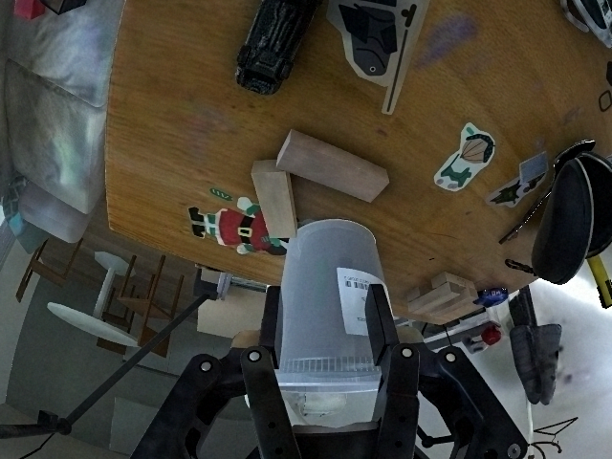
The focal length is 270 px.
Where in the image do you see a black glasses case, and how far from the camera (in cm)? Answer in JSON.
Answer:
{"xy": [576, 199], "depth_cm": 13.1}

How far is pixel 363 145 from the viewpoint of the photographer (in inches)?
6.96

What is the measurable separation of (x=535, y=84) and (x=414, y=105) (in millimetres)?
95

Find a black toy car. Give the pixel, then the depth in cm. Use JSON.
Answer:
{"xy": [281, 16], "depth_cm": 9.7}

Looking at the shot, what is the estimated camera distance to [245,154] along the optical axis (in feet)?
0.608

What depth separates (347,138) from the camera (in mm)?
173

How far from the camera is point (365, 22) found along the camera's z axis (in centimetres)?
11.1

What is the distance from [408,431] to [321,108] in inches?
6.56

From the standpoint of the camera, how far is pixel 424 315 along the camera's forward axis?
17.56 inches

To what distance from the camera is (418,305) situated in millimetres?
339

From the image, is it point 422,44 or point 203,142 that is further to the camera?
point 203,142

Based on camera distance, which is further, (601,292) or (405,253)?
(601,292)

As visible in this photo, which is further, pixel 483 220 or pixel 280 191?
pixel 483 220

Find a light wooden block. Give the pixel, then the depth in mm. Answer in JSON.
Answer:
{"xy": [417, 308], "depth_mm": 339}

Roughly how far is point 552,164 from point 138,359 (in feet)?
3.034

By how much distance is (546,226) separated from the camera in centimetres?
17.4

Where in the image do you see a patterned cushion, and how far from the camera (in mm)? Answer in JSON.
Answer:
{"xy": [11, 212], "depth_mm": 874}

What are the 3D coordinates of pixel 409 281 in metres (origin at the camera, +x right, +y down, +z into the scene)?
(0.137, 0.069, 0.336)

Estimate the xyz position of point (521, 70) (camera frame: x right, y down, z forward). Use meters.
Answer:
(0.138, -0.102, 0.114)

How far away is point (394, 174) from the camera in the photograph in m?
0.196

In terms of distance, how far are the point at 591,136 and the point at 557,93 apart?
76 millimetres
